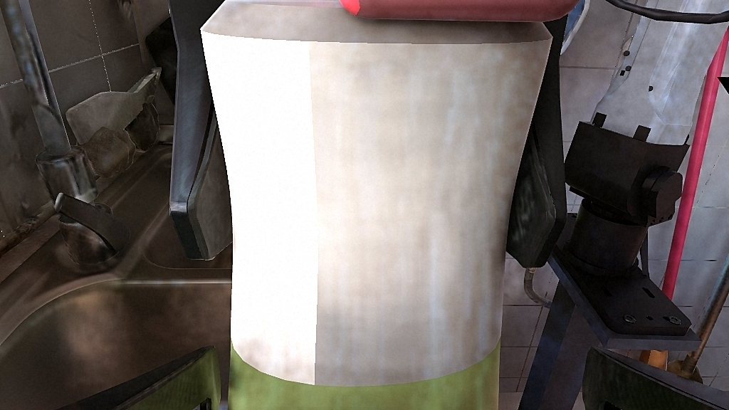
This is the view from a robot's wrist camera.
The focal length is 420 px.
[INFO] estimated depth of the metal tap at x=65, y=161 (centimetres): 38.0
[INFO] camera range to the surface at x=528, y=49 (centimetres): 5.8
[INFO] depth at the red broom handle at x=719, y=60 (centimetres): 74.2
[INFO] 3D distance between the dark tap lever at x=86, y=214 and the metal tap at x=65, y=161 (centimetres): 7.2
[INFO] est. distance the surface at x=430, y=284 to the red broom handle at x=719, y=60 (centimetres): 94.9
[INFO] sensor-to-dark tap lever at x=86, y=214 distance (centimetres): 34.4
